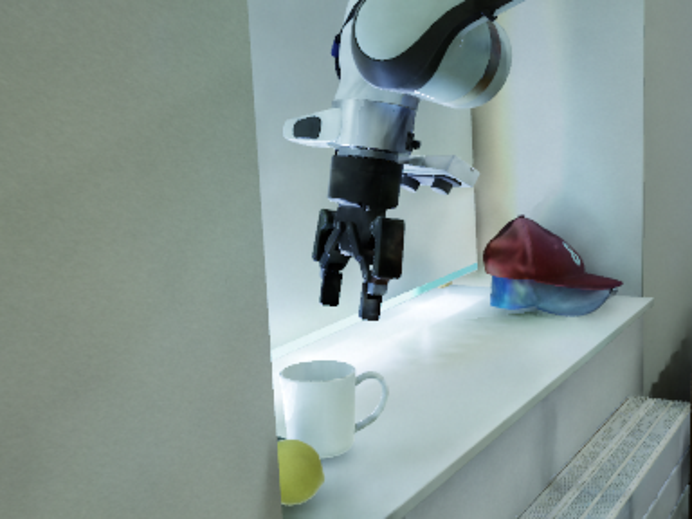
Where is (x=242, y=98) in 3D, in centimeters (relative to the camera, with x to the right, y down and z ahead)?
(-8.2, -12.8, 71.6)

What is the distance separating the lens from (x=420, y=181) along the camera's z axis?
0.99 meters

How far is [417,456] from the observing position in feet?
3.53

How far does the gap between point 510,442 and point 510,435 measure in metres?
0.01

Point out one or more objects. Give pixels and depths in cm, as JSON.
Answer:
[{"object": "blue cap", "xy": [518, 291], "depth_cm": 174.2}, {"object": "dark red cap", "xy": [550, 256], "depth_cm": 171.9}, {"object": "white mug", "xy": [330, 408], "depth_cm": 105.8}]

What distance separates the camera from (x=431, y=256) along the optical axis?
1.82m

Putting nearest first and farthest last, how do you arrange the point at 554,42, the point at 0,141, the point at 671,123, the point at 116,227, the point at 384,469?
the point at 0,141 < the point at 116,227 < the point at 384,469 < the point at 554,42 < the point at 671,123

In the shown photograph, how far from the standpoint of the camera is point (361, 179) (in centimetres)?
90.3

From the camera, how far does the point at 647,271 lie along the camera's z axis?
1.86 m

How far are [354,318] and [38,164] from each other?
1.05 metres

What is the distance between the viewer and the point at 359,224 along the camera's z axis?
91.9cm

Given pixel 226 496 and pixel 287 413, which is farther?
pixel 287 413

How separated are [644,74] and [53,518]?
151.0 centimetres

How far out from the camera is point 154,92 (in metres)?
0.63

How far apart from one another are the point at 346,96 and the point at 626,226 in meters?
1.09

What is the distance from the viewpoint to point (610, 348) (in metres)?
1.65

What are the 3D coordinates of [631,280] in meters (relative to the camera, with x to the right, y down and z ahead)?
(0.577, 0.042, 1.844)

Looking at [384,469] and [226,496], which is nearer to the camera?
[226,496]
